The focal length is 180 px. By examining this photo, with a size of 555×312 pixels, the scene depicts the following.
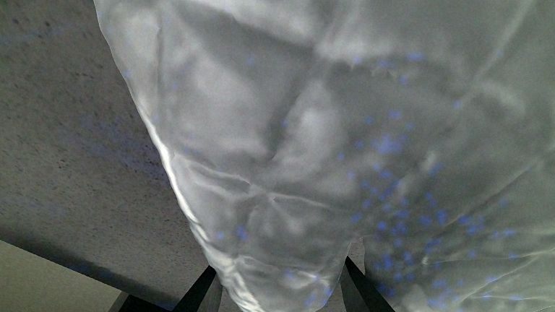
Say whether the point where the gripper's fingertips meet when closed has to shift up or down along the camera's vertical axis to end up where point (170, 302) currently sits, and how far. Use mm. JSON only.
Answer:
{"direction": "down", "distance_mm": 175}

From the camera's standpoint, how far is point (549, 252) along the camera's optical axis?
0.221 feet

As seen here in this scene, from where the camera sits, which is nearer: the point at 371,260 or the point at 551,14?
the point at 551,14

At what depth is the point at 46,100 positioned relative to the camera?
0.465ft

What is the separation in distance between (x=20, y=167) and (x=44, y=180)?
0.065 feet

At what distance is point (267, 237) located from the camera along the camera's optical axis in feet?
0.208

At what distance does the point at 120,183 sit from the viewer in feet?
0.585

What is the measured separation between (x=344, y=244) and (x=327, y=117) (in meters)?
0.050

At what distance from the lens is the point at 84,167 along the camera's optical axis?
0.556ft

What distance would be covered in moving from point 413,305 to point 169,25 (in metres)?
0.131

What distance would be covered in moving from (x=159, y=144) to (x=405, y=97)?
6.7cm

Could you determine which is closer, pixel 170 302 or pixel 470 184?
pixel 470 184

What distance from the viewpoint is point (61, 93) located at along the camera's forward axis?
0.140m

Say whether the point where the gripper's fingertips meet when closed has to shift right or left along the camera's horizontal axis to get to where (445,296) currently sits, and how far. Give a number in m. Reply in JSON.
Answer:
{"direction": "right", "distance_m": 0.069}

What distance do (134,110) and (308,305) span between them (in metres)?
0.180

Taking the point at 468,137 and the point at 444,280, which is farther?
the point at 444,280

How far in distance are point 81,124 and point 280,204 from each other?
0.637 ft

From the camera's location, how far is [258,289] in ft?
0.249

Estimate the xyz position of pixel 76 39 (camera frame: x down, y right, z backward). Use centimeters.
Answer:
(-8.0, -13.8, -12.4)

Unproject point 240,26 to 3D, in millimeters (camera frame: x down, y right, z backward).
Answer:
(-28, -8, -39)

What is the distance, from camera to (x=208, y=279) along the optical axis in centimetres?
7.3

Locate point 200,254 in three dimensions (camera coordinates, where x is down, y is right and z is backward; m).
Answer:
(0.125, -0.098, -0.229)

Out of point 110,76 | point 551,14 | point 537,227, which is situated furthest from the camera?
point 110,76

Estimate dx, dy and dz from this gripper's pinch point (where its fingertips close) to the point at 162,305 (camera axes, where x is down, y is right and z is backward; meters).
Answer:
(0.184, -0.182, -0.192)

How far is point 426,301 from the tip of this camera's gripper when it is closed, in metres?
0.064

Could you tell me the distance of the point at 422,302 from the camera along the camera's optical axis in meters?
0.078

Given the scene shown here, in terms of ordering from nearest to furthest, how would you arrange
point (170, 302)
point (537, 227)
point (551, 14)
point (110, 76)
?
1. point (551, 14)
2. point (537, 227)
3. point (110, 76)
4. point (170, 302)
